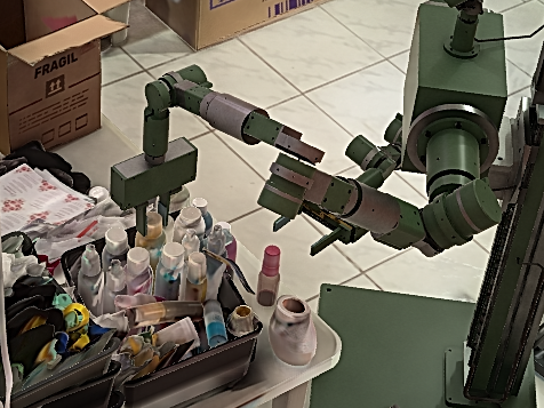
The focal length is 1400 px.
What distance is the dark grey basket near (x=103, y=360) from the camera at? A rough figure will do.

about 2.2 metres

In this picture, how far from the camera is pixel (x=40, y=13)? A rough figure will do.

about 3.1 metres

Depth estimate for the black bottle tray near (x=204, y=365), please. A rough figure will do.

about 2.4 metres

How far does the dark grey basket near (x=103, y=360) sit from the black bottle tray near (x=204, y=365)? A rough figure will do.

about 0.3 metres

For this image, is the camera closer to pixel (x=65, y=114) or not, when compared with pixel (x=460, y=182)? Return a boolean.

false

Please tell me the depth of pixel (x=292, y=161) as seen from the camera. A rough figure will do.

about 2.1 metres

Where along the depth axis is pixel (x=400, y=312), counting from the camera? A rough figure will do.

about 3.3 metres

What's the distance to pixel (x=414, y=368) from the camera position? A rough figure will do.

about 3.2 metres

